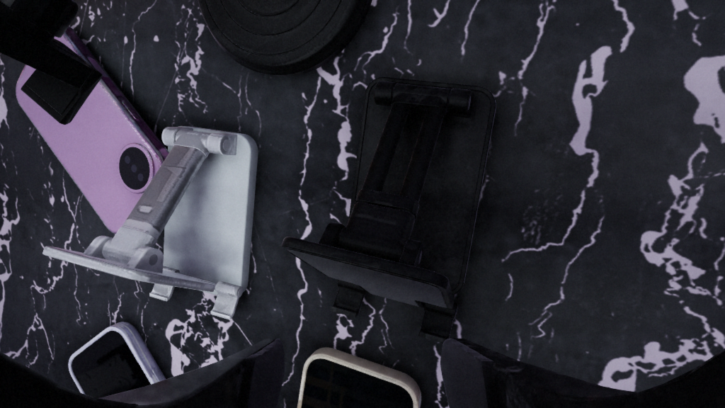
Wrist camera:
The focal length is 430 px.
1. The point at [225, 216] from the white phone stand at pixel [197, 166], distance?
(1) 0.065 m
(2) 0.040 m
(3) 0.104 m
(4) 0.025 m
(2)
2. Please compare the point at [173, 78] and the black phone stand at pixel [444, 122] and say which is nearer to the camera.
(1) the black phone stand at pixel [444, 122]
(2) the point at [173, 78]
(1)
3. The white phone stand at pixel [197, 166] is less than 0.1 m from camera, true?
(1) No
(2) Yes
(1)
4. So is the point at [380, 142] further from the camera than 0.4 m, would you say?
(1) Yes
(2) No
(2)
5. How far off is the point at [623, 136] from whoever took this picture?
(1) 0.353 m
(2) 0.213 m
(2)
